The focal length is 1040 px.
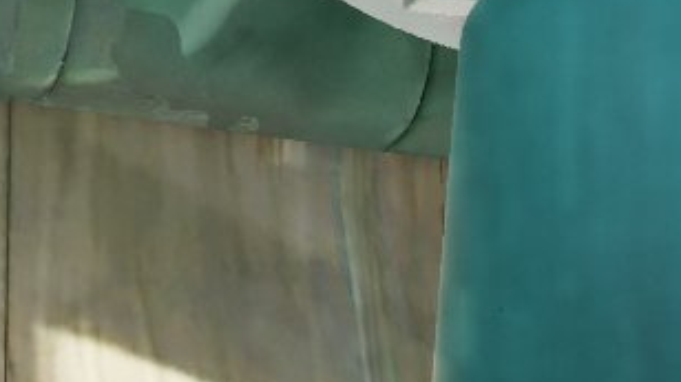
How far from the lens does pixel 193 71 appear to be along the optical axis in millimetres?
2031

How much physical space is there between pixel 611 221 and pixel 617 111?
0.047 ft

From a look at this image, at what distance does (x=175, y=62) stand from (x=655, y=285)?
1928mm

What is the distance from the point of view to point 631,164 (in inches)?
5.09

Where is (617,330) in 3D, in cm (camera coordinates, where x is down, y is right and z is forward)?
(1.7, 3.4, 12.7)

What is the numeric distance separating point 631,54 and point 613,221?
22 mm

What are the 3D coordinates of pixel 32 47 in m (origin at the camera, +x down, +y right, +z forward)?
(-0.243, -0.522, 1.877)

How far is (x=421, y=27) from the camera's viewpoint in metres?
0.414

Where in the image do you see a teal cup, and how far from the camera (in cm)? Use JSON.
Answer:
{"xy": [653, 138], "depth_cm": 12.9}

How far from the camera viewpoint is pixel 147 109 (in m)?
2.073

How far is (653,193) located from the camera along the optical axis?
0.419ft

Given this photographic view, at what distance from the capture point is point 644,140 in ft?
0.424

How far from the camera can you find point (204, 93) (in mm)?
2070

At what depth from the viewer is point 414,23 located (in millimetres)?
409

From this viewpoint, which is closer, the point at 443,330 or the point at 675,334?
the point at 675,334

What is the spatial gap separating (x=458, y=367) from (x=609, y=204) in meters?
0.033
